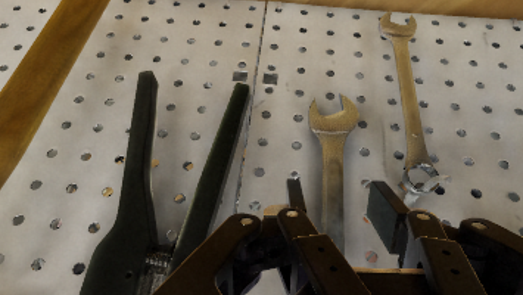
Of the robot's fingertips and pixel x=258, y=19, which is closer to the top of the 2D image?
pixel x=258, y=19

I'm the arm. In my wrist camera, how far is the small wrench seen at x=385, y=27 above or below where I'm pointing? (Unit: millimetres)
94 up

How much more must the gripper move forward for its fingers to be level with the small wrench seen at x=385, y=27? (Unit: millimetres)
119

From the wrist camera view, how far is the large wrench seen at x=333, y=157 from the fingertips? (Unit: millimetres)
41

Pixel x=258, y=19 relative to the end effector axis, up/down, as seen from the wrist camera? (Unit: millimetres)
103 up

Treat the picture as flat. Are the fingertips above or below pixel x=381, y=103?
below

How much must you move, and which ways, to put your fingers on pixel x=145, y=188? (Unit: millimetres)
109 to the left, 0 up, 5 forward

